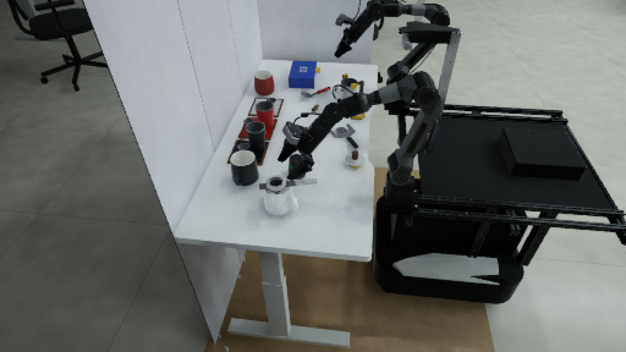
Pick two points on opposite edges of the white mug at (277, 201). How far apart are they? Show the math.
Real size ≈ 10.4 cm
Endpoints: (265, 203), (297, 199)
Apparent size = sqrt((297 - 265)^2 + (203 - 199)^2) = 32 px
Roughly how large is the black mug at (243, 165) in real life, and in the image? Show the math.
Real size ≈ 12.4 cm
Endpoints: (242, 150), (246, 185)
Apparent size = sqrt((246 - 242)^2 + (185 - 150)^2) = 35 px
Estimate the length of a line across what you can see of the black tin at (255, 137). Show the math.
Real size ≈ 11.1 cm
Endpoints: (255, 121), (255, 151)
Apparent size = 151 - 121 = 30 px
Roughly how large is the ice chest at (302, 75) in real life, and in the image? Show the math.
Real size ≈ 12.9 cm
Endpoints: (288, 75), (316, 75)
Apparent size = 316 - 288 = 28 px
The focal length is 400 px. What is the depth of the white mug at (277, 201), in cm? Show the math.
Distance from the camera = focal length * real size / apparent size = 400 * 10.4 / 32 = 130.0 cm
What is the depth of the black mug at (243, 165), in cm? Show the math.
Distance from the camera = focal length * real size / apparent size = 400 * 12.4 / 35 = 141.7 cm
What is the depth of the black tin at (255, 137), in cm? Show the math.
Distance from the camera = focal length * real size / apparent size = 400 * 11.1 / 30 = 148.0 cm
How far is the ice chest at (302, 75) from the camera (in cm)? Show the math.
Distance from the camera = focal length * real size / apparent size = 400 * 12.9 / 28 = 184.3 cm
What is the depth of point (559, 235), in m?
2.146
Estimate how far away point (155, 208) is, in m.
2.334
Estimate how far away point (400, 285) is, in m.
1.769
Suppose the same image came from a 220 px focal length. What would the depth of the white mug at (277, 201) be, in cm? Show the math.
Distance from the camera = focal length * real size / apparent size = 220 * 10.4 / 32 = 71.5 cm
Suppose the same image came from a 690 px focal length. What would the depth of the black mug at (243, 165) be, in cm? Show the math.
Distance from the camera = focal length * real size / apparent size = 690 * 12.4 / 35 = 244.5 cm
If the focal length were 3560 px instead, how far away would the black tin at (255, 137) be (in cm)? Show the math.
Distance from the camera = focal length * real size / apparent size = 3560 * 11.1 / 30 = 1317.2 cm
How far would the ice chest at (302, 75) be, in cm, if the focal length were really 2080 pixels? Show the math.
Distance from the camera = focal length * real size / apparent size = 2080 * 12.9 / 28 = 958.3 cm
